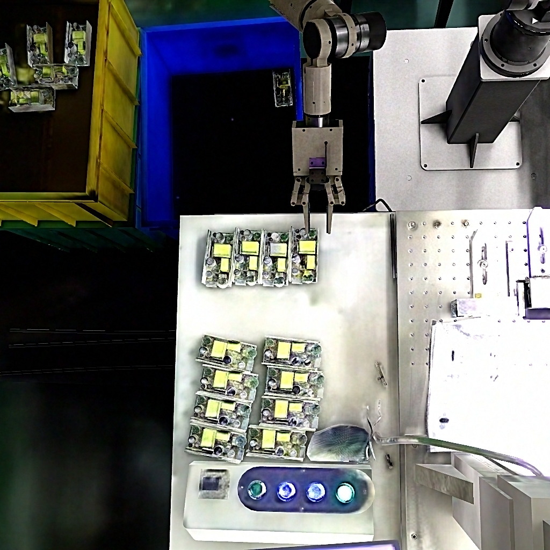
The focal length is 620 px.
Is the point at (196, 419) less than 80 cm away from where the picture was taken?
no

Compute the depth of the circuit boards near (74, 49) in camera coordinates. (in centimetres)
147 cm

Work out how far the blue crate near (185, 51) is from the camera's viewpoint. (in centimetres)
171 cm

